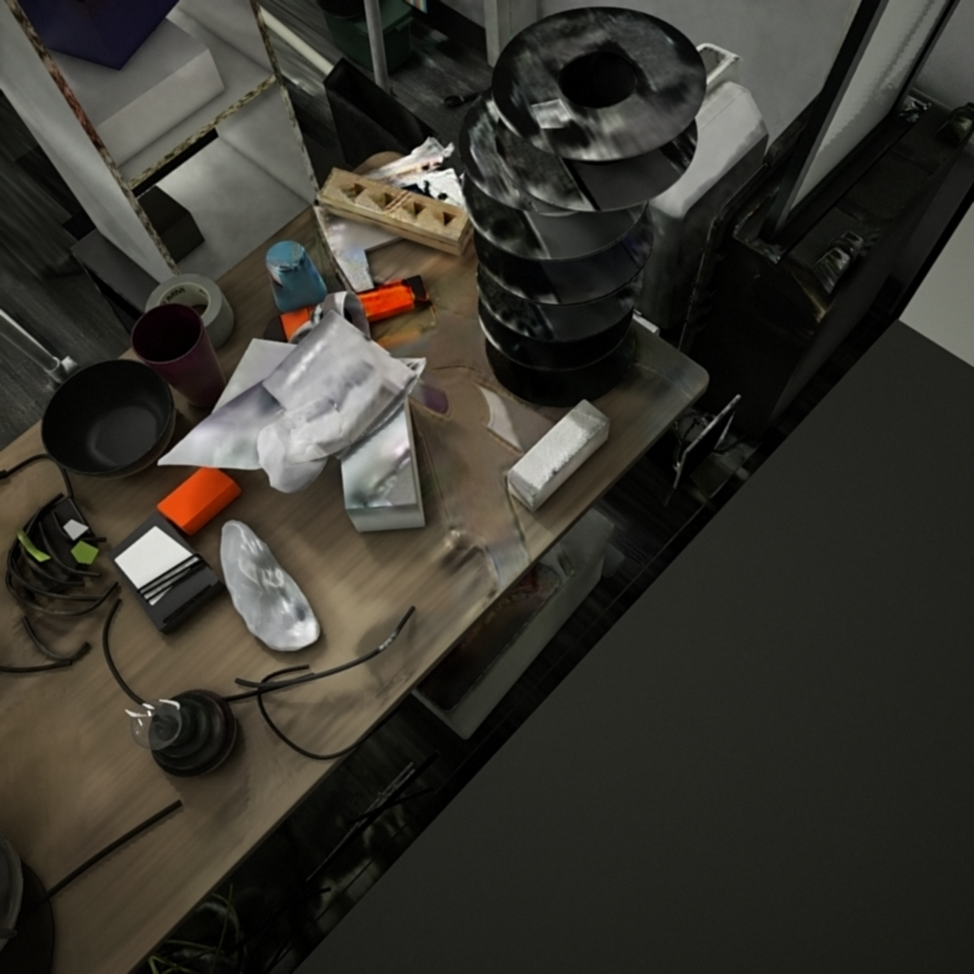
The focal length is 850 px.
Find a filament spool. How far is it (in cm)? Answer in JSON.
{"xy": [584, 119], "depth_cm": 77.0}
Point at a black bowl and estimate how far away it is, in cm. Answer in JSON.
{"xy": [129, 431], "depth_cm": 114.0}
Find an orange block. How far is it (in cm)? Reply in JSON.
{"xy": [199, 488], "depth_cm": 106.7}
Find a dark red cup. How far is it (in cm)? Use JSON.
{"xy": [173, 339], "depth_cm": 110.8}
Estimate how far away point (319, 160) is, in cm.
163.8
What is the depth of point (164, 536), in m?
1.05
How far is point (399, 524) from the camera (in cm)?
104.7
